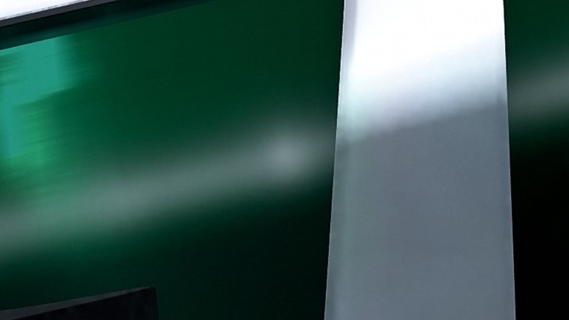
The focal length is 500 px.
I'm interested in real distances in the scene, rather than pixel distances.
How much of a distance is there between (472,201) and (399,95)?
5.0 cm

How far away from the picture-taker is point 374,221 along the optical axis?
18.4 cm

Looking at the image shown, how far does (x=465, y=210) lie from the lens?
0.180 m

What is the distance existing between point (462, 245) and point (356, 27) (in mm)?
97

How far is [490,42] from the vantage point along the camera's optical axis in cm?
19.5

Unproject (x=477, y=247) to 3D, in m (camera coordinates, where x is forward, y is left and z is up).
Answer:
(0.176, -0.070, -0.032)

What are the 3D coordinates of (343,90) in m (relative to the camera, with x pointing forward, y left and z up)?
(0.199, -0.024, 0.028)

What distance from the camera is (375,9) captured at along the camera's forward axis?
0.206m

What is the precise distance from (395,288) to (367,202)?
0.032m

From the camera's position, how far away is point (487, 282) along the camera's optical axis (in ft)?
0.566

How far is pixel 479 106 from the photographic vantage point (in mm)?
189

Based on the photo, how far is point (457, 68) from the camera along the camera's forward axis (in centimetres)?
19.4

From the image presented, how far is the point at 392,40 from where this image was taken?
201 millimetres

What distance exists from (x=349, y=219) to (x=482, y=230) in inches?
1.93

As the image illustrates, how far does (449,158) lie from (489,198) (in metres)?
0.021

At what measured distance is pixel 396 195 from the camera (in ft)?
0.606

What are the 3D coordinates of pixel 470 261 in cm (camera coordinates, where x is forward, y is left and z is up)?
(17.5, -6.7, -3.7)

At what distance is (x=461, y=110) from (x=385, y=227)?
5.5 centimetres
